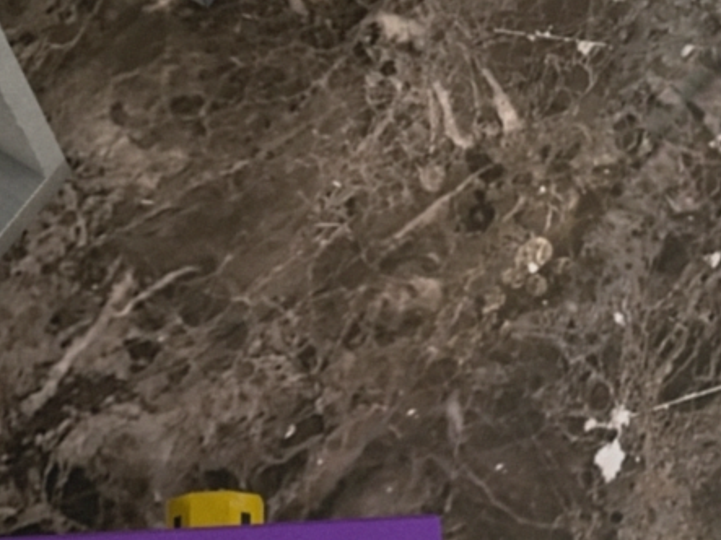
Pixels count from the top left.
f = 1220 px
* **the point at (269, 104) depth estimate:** 37 cm
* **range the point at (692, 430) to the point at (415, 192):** 10 cm
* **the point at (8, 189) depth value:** 35 cm
